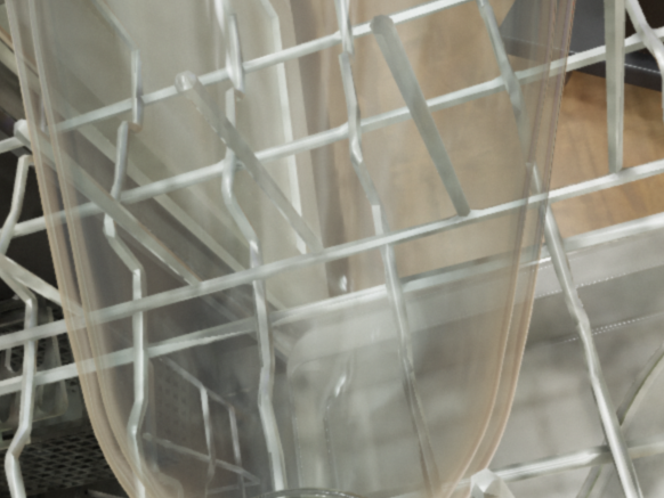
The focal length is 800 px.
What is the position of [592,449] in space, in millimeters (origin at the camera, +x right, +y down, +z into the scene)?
(65, 50, 200)

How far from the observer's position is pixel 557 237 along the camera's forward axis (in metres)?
0.222

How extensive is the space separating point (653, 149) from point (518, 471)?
2.424ft

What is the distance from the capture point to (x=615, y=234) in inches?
8.69

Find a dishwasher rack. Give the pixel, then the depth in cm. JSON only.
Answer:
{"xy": [634, 462], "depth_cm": 21.3}

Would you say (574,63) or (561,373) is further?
(561,373)

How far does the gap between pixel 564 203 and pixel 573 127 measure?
9.8cm

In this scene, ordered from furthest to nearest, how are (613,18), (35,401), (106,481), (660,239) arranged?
(106,481)
(660,239)
(35,401)
(613,18)

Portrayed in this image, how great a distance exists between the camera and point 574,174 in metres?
0.876

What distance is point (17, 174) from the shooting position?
283 mm

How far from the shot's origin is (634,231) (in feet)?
0.721

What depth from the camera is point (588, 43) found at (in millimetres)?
836

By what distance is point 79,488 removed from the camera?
2.089ft

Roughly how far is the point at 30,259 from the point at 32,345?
0.258 meters

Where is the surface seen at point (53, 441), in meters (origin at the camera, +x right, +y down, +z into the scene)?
(-0.185, 0.128, 0.533)

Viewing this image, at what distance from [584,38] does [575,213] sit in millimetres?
186

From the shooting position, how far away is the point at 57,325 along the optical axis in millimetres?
259

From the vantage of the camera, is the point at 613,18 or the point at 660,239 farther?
the point at 660,239
